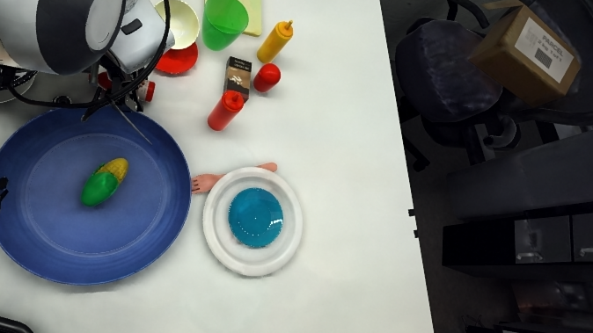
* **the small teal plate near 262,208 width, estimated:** 98 millimetres
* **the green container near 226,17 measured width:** 91 millimetres
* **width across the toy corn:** 39 millimetres
